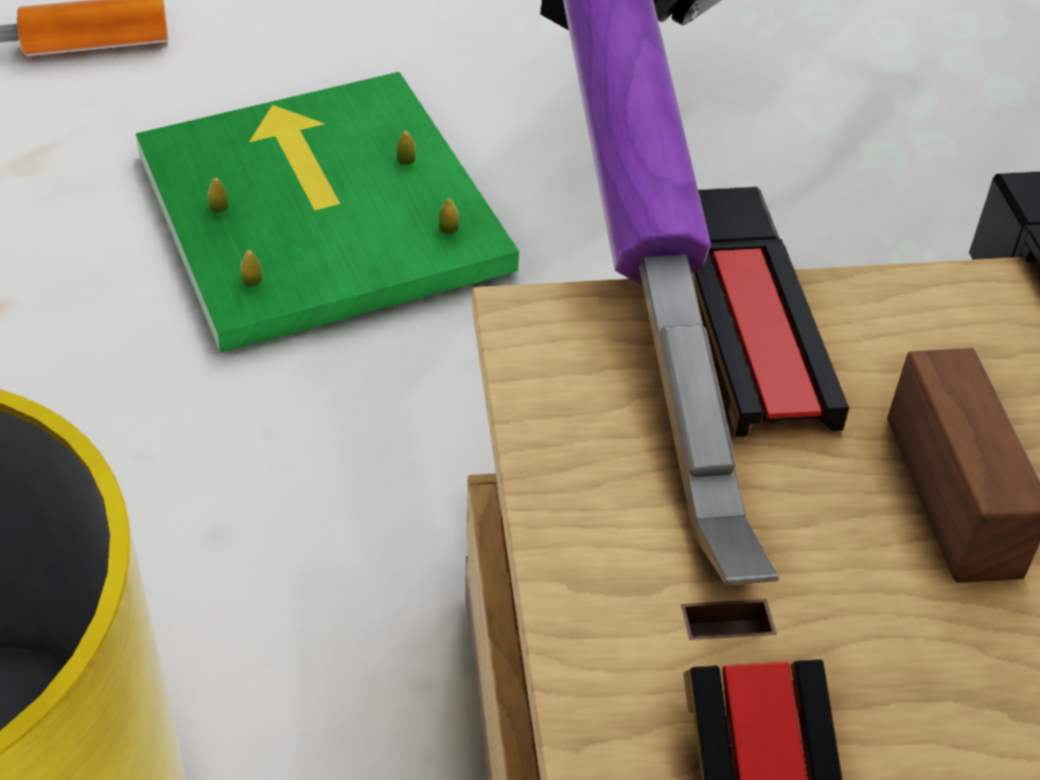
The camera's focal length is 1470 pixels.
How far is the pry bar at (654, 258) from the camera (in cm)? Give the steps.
Actual span ≈ 1.5 cm
Edge pixels: (613, 267), (709, 248)
Apparent span = √((709 − 613)² + (267 − 248)²) = 98 px
Distance = focal length × actual span / apparent span = 1470 × 1.5 / 98 = 22.5 cm
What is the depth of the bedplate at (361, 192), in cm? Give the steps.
Actual span ≈ 7.9 cm
Edge pixels: (176, 243), (462, 165)
Apparent span = √((462 − 176)² + (243 − 165)²) = 296 px
Distance = focal length × actual span / apparent span = 1470 × 7.9 / 296 = 39.2 cm
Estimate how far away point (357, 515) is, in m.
0.32
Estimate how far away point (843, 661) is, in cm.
18.8
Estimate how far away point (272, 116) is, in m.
0.41
